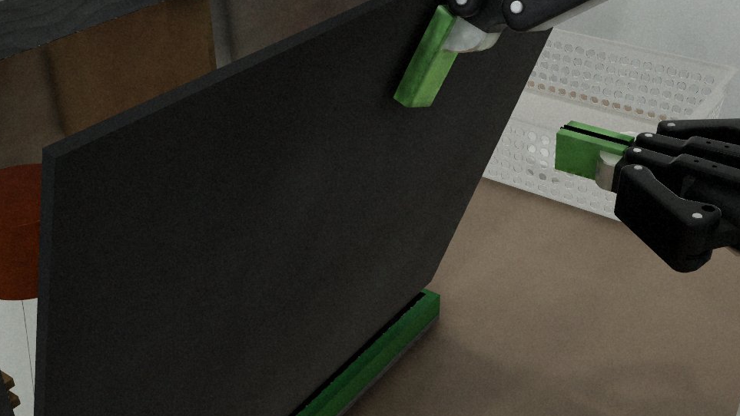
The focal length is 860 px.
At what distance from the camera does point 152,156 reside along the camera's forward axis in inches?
8.29

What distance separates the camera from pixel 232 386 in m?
0.366

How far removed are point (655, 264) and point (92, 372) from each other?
51.2cm

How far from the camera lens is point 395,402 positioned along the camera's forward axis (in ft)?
1.783

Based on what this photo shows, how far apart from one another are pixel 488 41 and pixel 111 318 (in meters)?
0.155

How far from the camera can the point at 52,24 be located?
299 millimetres

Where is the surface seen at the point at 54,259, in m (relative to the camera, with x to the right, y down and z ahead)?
(-0.074, 0.012, 0.202)

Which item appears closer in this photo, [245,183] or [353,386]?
[245,183]

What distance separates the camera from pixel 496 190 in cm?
76.3

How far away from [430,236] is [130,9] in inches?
9.34

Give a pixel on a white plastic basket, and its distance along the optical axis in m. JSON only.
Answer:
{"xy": [532, 112], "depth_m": 0.889}

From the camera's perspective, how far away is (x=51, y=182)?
18.6 cm

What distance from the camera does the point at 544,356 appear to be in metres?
0.578

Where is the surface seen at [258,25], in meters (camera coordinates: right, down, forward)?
(-0.069, -0.113, 0.535)

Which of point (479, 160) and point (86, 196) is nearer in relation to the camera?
point (86, 196)

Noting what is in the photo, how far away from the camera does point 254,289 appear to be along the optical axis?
0.321 meters

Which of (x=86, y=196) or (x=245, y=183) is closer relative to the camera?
(x=86, y=196)

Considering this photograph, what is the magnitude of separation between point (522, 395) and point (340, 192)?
0.882ft
